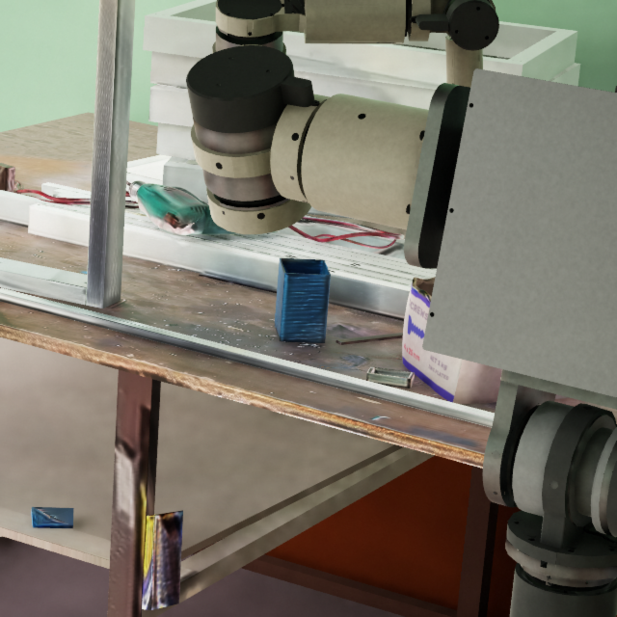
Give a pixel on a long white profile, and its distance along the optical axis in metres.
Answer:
(227, 261), 2.948 metres

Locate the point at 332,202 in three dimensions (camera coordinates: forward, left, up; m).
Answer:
(2.083, -0.023, 0.103)

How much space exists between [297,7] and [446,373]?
0.470 metres

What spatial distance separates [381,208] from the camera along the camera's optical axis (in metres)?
2.050

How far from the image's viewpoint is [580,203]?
6.231ft

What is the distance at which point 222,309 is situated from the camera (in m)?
2.814

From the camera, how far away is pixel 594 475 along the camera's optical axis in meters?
1.947

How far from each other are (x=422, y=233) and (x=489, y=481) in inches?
9.46

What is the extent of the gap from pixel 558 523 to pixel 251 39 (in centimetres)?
73.2

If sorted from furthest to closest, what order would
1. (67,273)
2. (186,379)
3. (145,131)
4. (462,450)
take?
(145,131) > (67,273) > (186,379) > (462,450)

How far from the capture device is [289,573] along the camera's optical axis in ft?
12.694

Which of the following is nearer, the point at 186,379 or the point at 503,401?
the point at 503,401

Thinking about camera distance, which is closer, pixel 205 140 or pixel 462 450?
pixel 205 140

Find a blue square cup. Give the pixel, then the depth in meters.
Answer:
(305, 301), 2.687 meters

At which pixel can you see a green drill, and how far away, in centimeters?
[185,206], 298.8 centimeters

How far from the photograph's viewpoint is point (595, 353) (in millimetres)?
1894

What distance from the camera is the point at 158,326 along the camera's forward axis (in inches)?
107.19

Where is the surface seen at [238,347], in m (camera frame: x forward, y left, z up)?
(2.663, 0.087, -0.049)

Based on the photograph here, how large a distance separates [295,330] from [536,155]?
825 millimetres

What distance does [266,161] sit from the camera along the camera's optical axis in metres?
2.122
